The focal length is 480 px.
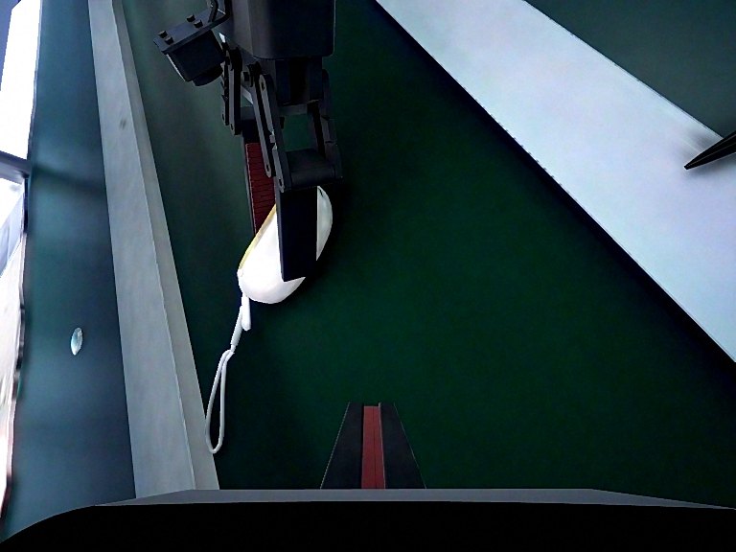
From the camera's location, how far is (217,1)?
0.227 meters

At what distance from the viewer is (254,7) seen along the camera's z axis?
0.207m

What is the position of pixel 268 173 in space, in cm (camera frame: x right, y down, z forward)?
(-5.4, -5.5, 26.1)

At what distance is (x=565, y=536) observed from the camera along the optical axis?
23mm

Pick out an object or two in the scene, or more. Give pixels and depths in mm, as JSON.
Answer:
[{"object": "white rounded casing", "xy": [265, 260], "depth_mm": 327}]

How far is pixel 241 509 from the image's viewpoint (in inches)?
0.92

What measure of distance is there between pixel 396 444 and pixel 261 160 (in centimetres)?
24.8

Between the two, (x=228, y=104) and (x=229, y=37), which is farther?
(x=228, y=104)

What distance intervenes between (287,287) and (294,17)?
0.169 meters

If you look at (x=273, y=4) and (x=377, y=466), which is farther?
(x=273, y=4)

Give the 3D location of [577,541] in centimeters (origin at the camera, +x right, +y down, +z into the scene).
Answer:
(1.0, 1.3, 2.3)

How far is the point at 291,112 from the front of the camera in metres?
0.258

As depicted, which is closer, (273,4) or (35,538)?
(35,538)

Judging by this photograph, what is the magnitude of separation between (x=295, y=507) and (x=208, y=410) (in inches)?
14.57

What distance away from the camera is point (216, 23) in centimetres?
22.9

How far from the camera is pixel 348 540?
0.90 inches

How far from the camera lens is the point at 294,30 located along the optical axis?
0.216 m
